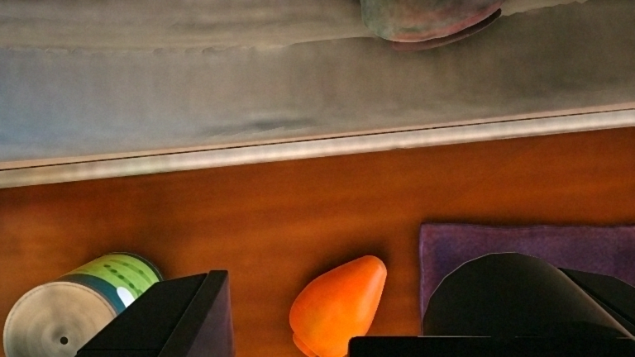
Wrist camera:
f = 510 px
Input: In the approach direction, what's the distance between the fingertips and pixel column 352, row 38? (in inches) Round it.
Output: 3 in
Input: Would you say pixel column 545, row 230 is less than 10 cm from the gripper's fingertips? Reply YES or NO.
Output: NO
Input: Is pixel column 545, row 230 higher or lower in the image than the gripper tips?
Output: higher
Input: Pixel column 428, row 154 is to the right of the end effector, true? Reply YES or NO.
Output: YES
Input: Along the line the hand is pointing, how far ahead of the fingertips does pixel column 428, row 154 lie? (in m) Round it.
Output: 0.15 m
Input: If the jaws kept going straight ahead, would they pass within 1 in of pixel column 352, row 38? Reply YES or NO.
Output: NO
